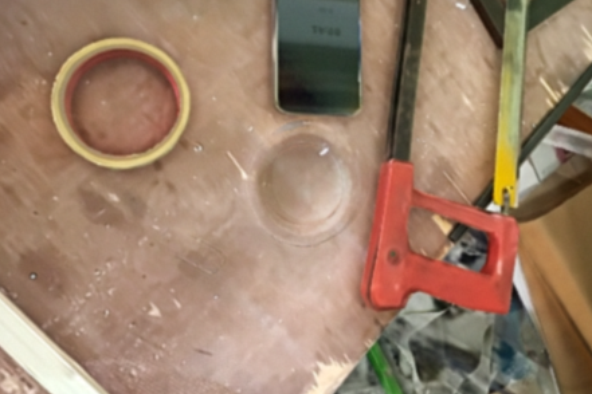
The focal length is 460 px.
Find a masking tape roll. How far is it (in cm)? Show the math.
Location: (79, 63)
Endpoints: (59, 72), (182, 133)
Apparent size = √((182 − 59)² + (133 − 72)²) = 137 px
Physical size ≈ 9.1 cm
Depth = focal length × physical size ÷ apparent size = 460 × 9.1 ÷ 137 = 30.6 cm
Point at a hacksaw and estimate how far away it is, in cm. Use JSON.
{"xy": [396, 260], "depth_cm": 37.1}
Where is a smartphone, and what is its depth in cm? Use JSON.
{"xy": [334, 75], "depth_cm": 38.7}
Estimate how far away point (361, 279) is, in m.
0.386
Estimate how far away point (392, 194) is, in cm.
37.8
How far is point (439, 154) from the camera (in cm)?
42.2
